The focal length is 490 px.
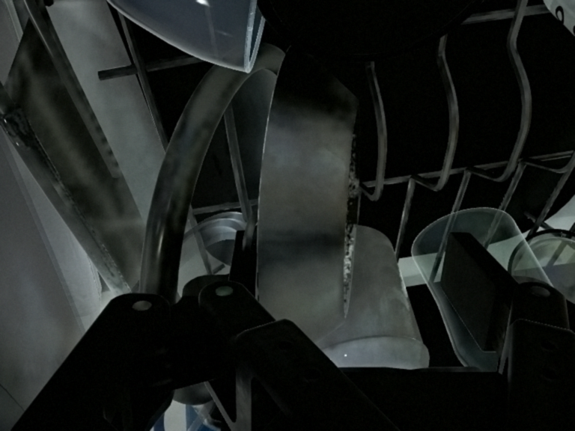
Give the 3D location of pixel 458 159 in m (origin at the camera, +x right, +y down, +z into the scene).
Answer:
(0.119, -0.039, 0.339)

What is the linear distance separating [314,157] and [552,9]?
11.6 cm

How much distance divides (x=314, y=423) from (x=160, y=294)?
0.07 m

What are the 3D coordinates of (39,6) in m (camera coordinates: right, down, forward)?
(-0.079, -0.067, 0.156)

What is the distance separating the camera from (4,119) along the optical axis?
119 mm

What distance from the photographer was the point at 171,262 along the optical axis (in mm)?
134

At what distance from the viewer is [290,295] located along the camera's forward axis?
15.4 cm

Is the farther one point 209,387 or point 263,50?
point 263,50

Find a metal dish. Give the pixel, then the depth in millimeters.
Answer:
[301, 286], 155 millimeters

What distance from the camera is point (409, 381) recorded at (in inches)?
3.66

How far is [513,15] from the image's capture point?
0.20 meters

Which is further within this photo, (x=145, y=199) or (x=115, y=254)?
(x=145, y=199)

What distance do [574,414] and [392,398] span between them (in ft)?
0.09

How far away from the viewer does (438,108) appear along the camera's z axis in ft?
0.98

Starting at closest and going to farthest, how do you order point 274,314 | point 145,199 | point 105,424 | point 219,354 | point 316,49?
1. point 105,424
2. point 219,354
3. point 274,314
4. point 316,49
5. point 145,199

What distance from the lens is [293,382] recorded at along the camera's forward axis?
0.270 feet

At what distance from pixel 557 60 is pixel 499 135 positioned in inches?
2.29

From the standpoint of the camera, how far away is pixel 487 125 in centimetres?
31.7
